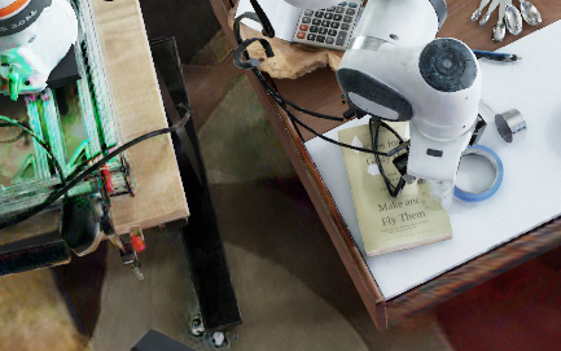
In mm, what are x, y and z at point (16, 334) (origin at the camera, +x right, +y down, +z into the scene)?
(-518, 312, 2356)

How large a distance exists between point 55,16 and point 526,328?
109.4 cm

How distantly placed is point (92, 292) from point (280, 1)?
0.706 meters

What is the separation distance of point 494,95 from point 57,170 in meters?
0.750

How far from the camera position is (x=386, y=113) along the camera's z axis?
1.495 m

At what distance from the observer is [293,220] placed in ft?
7.749

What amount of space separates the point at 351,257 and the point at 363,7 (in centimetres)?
43.2

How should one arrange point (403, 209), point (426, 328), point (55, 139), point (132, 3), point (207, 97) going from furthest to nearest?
point (207, 97) → point (426, 328) → point (403, 209) → point (132, 3) → point (55, 139)

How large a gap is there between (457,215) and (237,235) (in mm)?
585

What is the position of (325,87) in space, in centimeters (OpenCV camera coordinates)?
(7.6, -14.7, 201.3)

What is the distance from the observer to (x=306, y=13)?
2.027 metres

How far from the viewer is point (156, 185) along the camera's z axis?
5.423ft

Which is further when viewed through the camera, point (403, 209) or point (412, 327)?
point (412, 327)

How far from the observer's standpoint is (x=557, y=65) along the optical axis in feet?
6.492

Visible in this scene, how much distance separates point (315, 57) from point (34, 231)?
58.9 centimetres

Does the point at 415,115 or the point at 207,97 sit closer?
the point at 415,115

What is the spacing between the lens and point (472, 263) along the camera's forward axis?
191.3cm

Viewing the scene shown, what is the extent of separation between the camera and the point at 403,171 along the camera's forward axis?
64.91 inches

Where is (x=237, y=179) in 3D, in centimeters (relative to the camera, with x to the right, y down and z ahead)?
(-8.5, 0.8, 240.5)

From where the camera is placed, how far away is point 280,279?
7.621 feet

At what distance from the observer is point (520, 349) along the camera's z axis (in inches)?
87.62

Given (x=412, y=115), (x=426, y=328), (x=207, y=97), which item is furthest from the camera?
(x=207, y=97)

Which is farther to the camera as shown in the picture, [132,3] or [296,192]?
[296,192]
